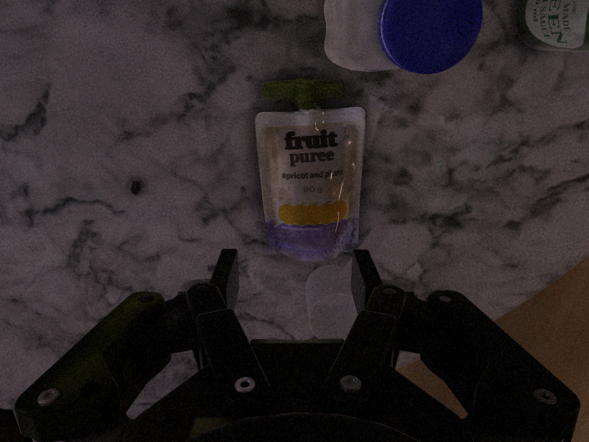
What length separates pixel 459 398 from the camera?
0.139 meters

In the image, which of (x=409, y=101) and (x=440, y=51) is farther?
(x=409, y=101)

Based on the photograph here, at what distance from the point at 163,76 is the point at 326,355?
0.248m

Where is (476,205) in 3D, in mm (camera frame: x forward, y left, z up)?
(346, -147, 13)

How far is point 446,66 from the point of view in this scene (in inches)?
6.85

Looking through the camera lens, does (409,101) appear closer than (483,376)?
No

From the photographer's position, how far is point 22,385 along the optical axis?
1.323 ft

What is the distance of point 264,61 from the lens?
0.299 m

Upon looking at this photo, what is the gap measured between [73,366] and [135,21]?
0.813 feet

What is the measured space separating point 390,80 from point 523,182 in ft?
0.450

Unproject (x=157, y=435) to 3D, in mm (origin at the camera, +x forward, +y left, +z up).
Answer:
(98, 31, -49)

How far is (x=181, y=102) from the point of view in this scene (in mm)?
308

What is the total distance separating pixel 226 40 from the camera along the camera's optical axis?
0.293 m

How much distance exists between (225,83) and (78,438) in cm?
25.0

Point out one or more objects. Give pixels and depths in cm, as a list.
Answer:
- small plastic packet (296,192): 30.9 cm

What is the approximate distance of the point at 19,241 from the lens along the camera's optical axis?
0.346m

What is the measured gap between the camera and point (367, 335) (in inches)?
4.83

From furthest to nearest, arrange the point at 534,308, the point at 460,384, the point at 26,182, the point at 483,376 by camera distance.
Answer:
the point at 534,308 > the point at 26,182 > the point at 460,384 > the point at 483,376
